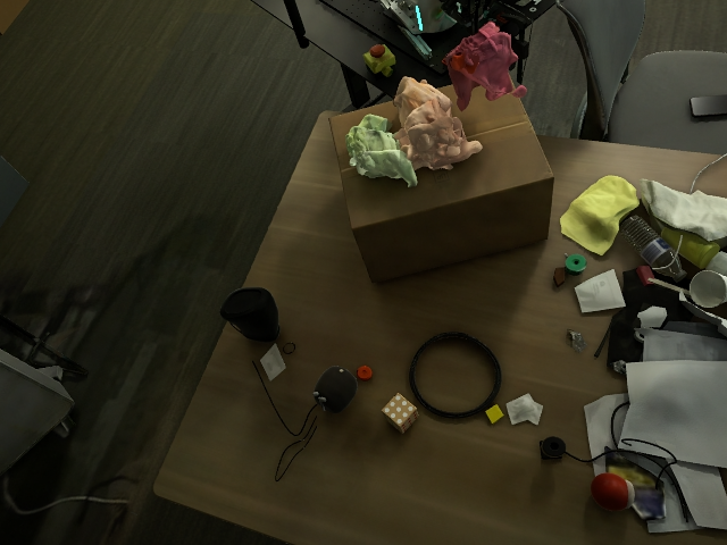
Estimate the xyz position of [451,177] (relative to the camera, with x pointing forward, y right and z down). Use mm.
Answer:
(1448, 199, -215)

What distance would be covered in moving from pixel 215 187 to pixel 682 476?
2187mm

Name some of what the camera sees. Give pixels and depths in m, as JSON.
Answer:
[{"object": "pale green cloth", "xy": [378, 142], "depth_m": 1.431}, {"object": "speaker", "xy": [250, 317], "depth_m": 1.483}, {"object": "yellow cloth", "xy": [586, 214], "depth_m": 1.604}, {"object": "grey boxy appliance", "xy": [3, 404], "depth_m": 2.155}]

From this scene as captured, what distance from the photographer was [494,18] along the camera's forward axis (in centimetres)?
188.1

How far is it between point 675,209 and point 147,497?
1.889 m

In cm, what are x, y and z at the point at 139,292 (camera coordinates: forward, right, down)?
(264.7, -93.4, 8.3)

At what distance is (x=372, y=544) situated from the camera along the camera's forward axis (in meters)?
1.343

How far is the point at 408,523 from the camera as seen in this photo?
1349 mm

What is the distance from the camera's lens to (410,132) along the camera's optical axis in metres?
1.386

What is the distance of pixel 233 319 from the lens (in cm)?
148.3

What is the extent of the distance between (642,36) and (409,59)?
149.1 cm

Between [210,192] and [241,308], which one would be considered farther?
[210,192]

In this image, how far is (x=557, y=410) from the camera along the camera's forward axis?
1407mm

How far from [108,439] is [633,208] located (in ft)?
6.368

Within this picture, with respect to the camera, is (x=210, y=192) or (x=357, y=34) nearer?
(x=357, y=34)

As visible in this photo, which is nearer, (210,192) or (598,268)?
(598,268)

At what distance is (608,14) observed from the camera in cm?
168.0

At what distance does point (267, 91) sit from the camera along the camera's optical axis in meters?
3.095
